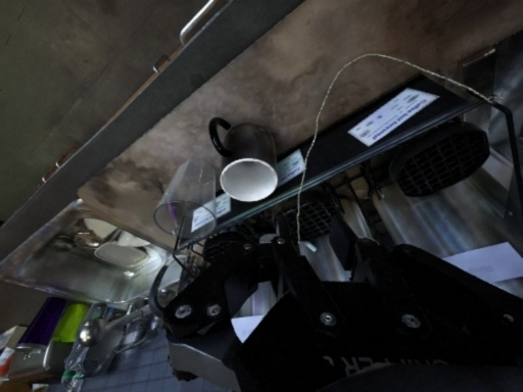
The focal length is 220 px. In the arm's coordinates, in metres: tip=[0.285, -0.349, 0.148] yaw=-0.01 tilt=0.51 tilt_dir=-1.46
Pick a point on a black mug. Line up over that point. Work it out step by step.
Black mug: at (247, 153)
Where the gripper would land: (277, 99)
Offset right in the image ≈ -0.047 m
Offset up in the image ≈ -0.034 m
Image right, in the arm's axes = (cos(yaw), sin(yaw)) = (cos(-0.01), sin(-0.01)) = (1.000, -0.010)
Image up, in the arm's axes = (-sin(yaw), cos(yaw)) = (0.010, 1.000)
Move = offset right * image right + offset up * image up = -0.047 * (1.000, -0.010) + (-0.034) * (0.010, 1.000) = (-0.047, -0.034) m
New position = tip + move = (0.285, -0.349) + (-0.047, -0.034) = (0.238, -0.383) m
Length of the move = sqrt((-0.047)^2 + (-0.034)^2) = 0.058 m
Lined up already (within 0.02 m)? 0.058 >= 0.02, so no
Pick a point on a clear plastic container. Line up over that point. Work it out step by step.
Clear plastic container: at (175, 217)
Where the gripper would land: (277, 99)
Offset right in the image ≈ -0.176 m
Offset up in the image ≈ -0.162 m
Image right, in the arm's axes = (cos(yaw), sin(yaw)) = (cos(-0.01), sin(-0.01)) = (1.000, -0.010)
Image up, in the arm's axes = (-sin(yaw), cos(yaw)) = (0.010, 1.000)
Move = offset right * image right + offset up * image up = -0.176 * (1.000, -0.010) + (-0.162) * (0.010, 1.000) = (-0.178, -0.160) m
New position = tip + move = (0.285, -0.349) + (-0.178, -0.160) = (0.107, -0.509) m
Length of the move = sqrt((-0.178)^2 + (-0.160)^2) = 0.239 m
Lined up already (within 0.02 m)? 0.239 >= 0.02, so no
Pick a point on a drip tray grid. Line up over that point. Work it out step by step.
Drip tray grid: at (445, 165)
Where the gripper would land: (277, 99)
Offset right in the image ≈ 0.216 m
Offset up in the image ≈ -0.048 m
Image right, in the arm's axes = (cos(yaw), sin(yaw)) = (cos(-0.01), sin(-0.01)) = (1.000, -0.010)
Image up, in the arm's axes = (-sin(yaw), cos(yaw)) = (0.010, 1.000)
Move = offset right * image right + offset up * image up = 0.216 * (1.000, -0.010) + (-0.048) * (0.010, 1.000) = (0.216, -0.050) m
New position = tip + move = (0.285, -0.349) + (0.216, -0.050) = (0.501, -0.399) m
Length of the move = sqrt(0.216^2 + (-0.050)^2) = 0.222 m
Lined up already (within 0.02 m)? 0.222 >= 0.02, so no
